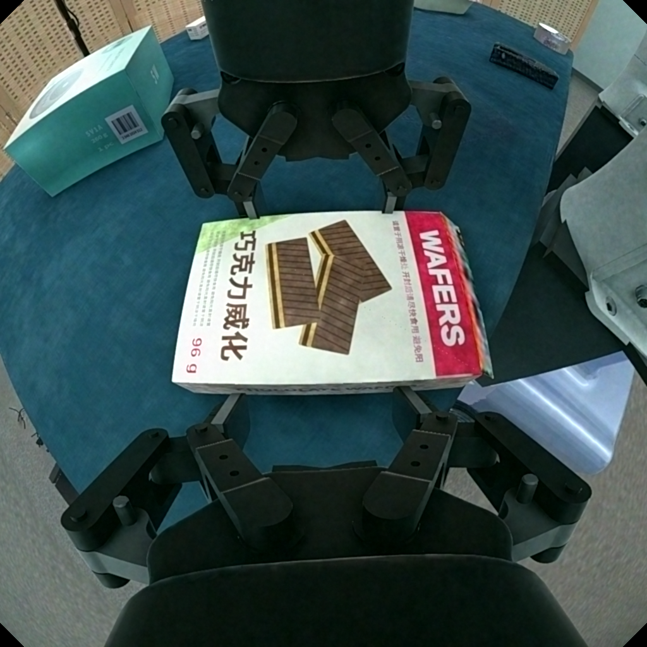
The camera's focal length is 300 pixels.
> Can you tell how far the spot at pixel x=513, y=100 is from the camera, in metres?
about 0.27m
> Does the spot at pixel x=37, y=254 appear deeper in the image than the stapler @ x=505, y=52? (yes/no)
no
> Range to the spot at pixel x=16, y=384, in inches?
about 7in
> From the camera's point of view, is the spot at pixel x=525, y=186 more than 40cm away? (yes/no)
no
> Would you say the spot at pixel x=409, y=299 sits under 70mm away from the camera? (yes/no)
no
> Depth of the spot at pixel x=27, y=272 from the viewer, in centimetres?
about 21cm
